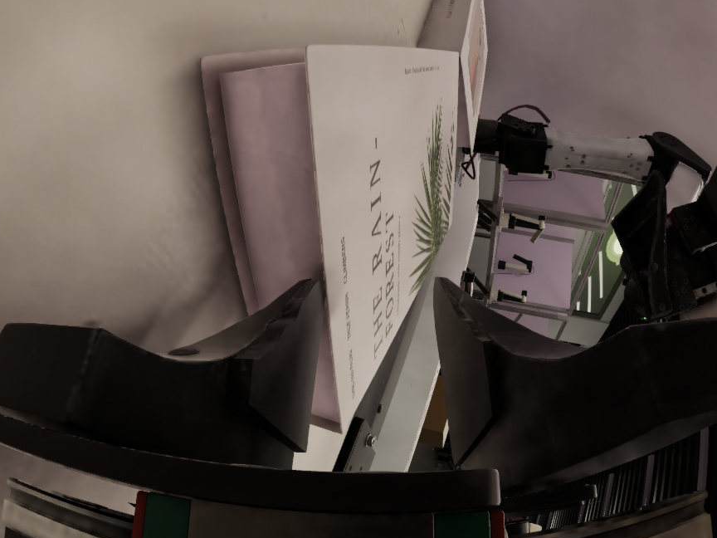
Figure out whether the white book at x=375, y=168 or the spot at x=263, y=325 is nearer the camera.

The spot at x=263, y=325

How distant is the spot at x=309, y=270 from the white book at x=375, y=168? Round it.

~6 cm

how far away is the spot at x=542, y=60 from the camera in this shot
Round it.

~75 cm

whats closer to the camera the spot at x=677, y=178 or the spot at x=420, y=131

The spot at x=420, y=131

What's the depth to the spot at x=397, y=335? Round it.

~45 cm

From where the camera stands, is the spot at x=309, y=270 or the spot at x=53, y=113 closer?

The spot at x=53, y=113

